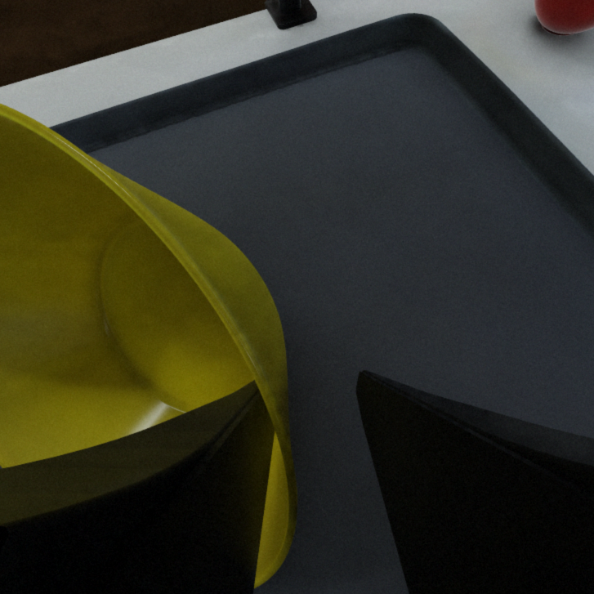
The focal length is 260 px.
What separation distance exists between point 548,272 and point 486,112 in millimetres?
149

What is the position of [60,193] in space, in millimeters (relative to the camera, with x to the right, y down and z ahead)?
(-92, -41, 103)

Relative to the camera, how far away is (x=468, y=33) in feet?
0.875

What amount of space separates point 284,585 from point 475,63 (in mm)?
387

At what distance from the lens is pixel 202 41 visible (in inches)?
11.57

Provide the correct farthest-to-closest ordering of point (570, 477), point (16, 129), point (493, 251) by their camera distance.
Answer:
point (493, 251) → point (16, 129) → point (570, 477)

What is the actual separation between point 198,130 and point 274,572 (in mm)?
303

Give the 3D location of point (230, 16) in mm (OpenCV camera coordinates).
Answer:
(-345, -1463, 1356)

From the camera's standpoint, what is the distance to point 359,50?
25.8 centimetres

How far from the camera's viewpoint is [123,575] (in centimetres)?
1.6

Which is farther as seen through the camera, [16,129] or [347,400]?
[347,400]

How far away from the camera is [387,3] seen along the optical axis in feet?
0.957

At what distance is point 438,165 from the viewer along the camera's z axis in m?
0.215

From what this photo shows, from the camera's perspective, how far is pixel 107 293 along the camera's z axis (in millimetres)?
156

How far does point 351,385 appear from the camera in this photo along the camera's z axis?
0.548 ft

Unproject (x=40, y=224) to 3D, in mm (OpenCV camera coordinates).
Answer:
(-113, -32, 116)

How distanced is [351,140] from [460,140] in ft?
0.297

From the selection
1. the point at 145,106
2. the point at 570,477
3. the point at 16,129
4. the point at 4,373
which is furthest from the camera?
the point at 145,106

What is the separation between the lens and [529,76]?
0.793 ft

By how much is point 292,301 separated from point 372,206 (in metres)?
0.099

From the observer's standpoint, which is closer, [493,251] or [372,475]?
[372,475]

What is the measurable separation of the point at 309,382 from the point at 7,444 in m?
0.158
